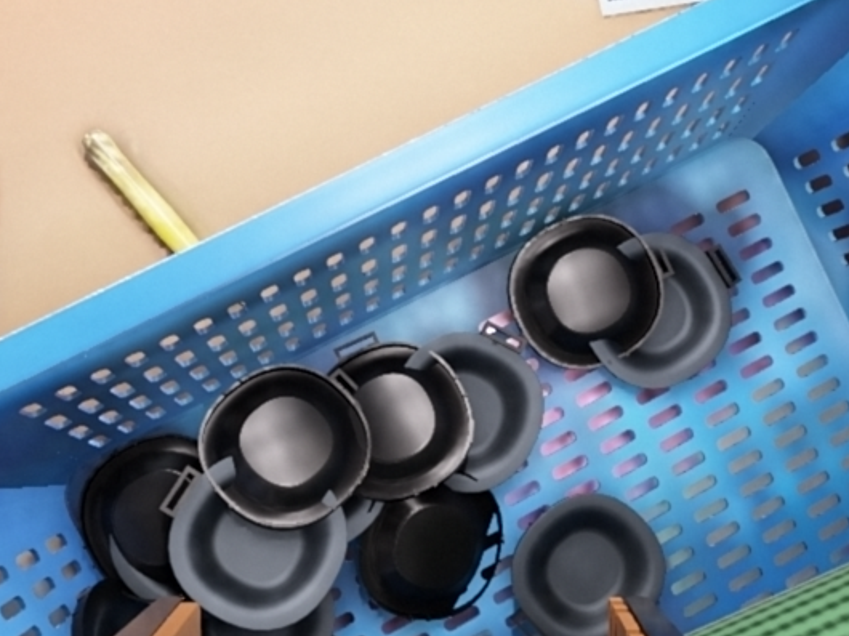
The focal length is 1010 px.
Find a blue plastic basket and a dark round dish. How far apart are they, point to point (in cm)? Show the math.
Blue plastic basket: at (20, 470), depth ~ 34.5 cm
Dark round dish: at (284, 415), depth ~ 37.6 cm
Gap in the image plane ~ 8.7 cm
Depth gap = 37.6 - 34.5 = 3.1 cm
Distance = sqrt(gap in the image plane**2 + depth gap**2) = sqrt(8.7**2 + 3.1**2) = 9.2 cm
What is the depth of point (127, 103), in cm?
39.7
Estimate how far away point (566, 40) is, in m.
0.420
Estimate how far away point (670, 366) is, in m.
0.414
